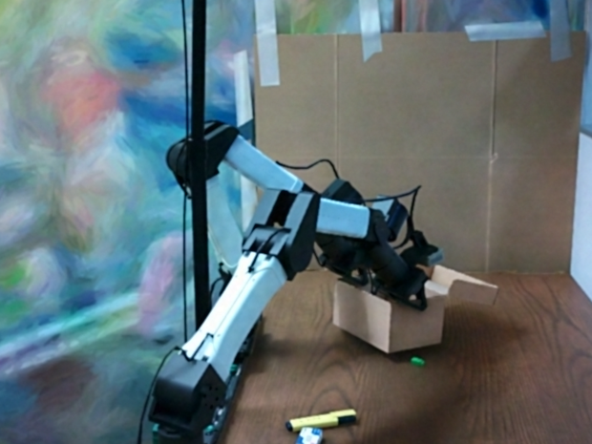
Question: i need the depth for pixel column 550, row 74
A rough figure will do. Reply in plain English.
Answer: Measured from the camera, pixel column 550, row 74 is 2.0 metres away.

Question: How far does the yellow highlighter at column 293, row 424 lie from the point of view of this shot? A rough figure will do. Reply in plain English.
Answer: The estimated depth of the yellow highlighter at column 293, row 424 from the camera is 1.3 metres.

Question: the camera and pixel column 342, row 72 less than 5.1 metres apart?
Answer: yes

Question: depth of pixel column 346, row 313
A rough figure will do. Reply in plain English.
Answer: The camera sees pixel column 346, row 313 at a depth of 1.7 metres.

